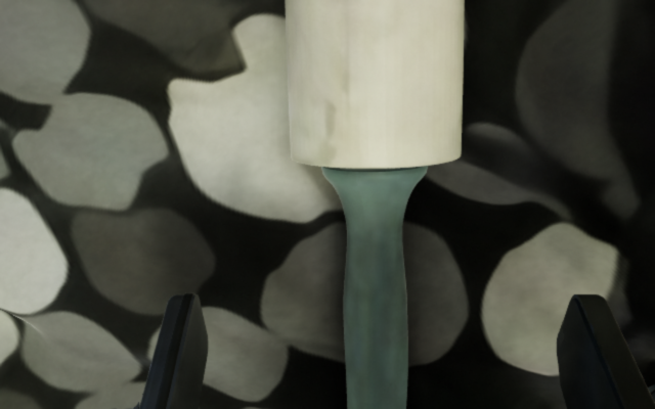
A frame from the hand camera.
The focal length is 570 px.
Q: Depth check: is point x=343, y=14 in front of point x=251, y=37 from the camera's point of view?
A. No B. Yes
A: B. Yes
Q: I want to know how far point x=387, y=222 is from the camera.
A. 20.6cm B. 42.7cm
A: A. 20.6cm
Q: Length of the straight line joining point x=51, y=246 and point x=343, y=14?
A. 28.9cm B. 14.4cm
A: B. 14.4cm
